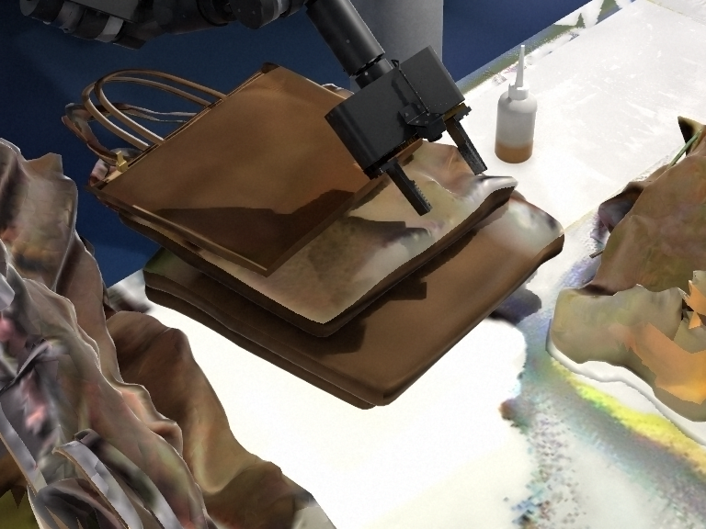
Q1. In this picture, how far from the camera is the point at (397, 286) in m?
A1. 1.20 meters

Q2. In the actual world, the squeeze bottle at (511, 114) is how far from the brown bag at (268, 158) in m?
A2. 0.37 meters

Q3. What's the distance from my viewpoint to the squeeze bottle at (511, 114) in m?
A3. 1.44 meters

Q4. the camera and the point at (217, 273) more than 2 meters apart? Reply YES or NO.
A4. NO

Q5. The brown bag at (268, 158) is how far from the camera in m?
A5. 1.27 meters

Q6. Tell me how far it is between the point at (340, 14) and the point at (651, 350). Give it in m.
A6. 0.52 meters

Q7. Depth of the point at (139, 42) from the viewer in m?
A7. 1.36 meters

